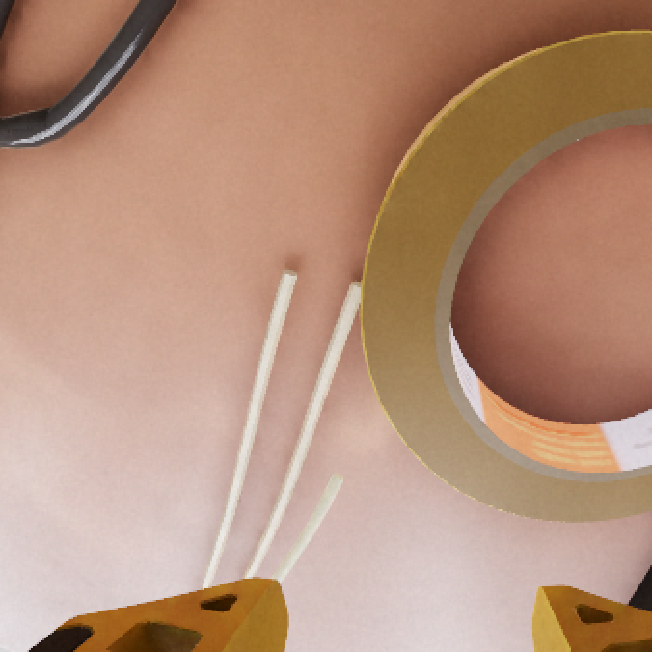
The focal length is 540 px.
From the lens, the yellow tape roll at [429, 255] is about 9.1 centimeters away.
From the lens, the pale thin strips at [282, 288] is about 11.6 centimeters away.
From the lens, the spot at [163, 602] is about 7.8 centimeters away.
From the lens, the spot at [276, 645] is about 8.7 centimeters away.
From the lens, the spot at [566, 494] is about 10.9 centimeters away.
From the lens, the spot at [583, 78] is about 7.4 centimeters away.
